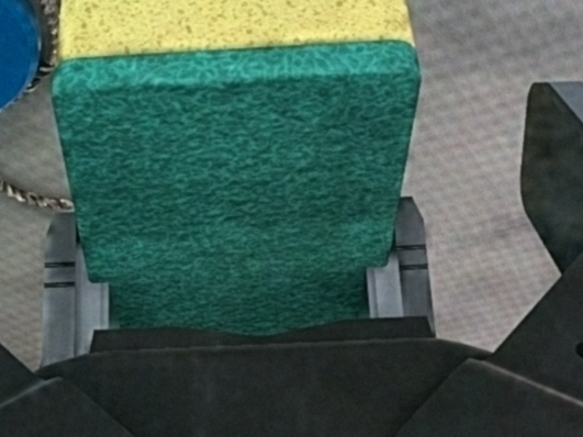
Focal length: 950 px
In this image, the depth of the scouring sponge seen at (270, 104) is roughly 14.9 centimetres.
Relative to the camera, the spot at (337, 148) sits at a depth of 16.0 centimetres.
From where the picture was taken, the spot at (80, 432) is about 6.4 centimetres away.
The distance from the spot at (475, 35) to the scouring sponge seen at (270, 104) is 26.3 centimetres.
